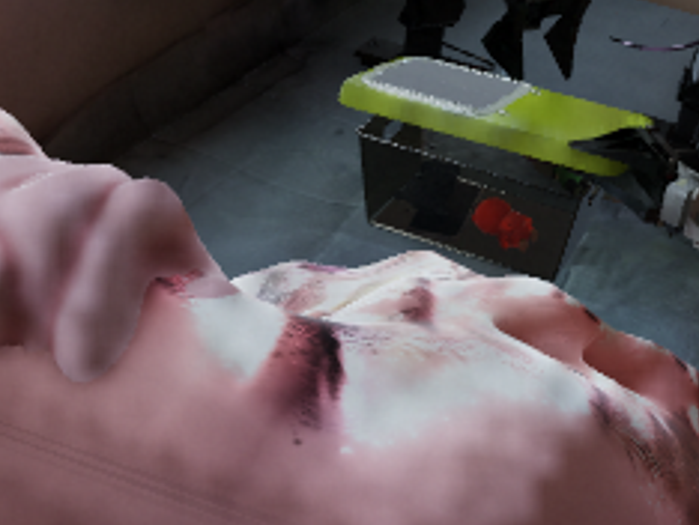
(1) So how far is the green lid at 530,126 from the spot at 88,398, in inches? Answer in a sentence.
Solution: That's roughly 32.1 in.
(2) Depth check: which is nearer the camera, the spot at 536,481 or the green lid at 530,126? Tell me briefly.
Solution: Going with the spot at 536,481.
(3) Verify: the spot at 386,466 has smaller depth from the camera than the spot at 604,177. (yes/no)
Solution: yes
(4) Which is at less depth: the spot at 551,40 or the spot at 88,398? Tell me briefly.
Solution: the spot at 88,398
(5) What's the depth to the spot at 631,416, in inches? Tell me briefly.
Solution: Approximately 25.3 in.
